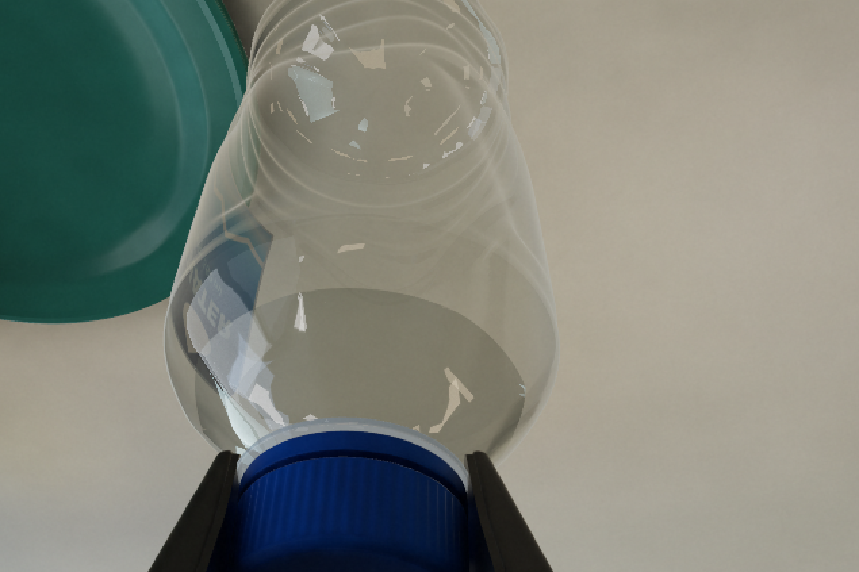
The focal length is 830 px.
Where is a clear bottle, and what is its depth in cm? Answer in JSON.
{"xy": [300, 249], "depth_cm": 10.6}
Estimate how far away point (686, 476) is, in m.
0.358
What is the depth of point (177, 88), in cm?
23.8
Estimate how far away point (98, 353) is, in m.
0.328
